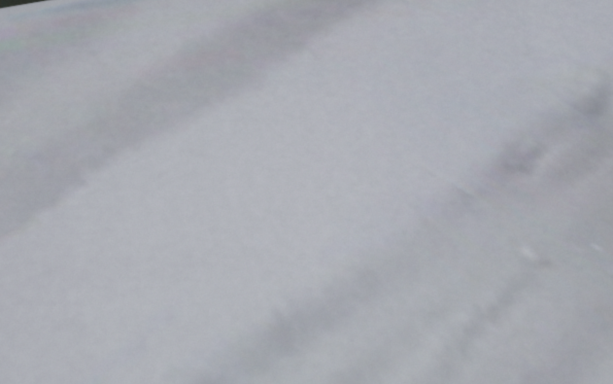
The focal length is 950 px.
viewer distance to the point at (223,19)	13.3 inches.
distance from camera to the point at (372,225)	10.9 inches.
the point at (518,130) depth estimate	11.9 inches.
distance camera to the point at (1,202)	11.0 inches.
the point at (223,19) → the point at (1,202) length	4.2 inches.
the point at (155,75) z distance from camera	12.5 inches.
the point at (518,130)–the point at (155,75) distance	4.8 inches.
